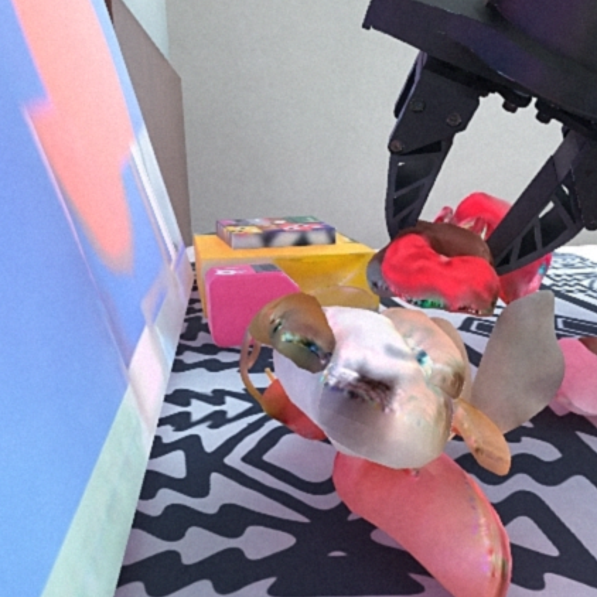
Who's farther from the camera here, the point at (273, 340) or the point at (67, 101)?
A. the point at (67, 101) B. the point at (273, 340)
A.
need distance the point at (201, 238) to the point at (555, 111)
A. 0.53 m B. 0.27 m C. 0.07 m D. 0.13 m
A.
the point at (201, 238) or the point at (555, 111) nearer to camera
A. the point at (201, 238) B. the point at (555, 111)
B.
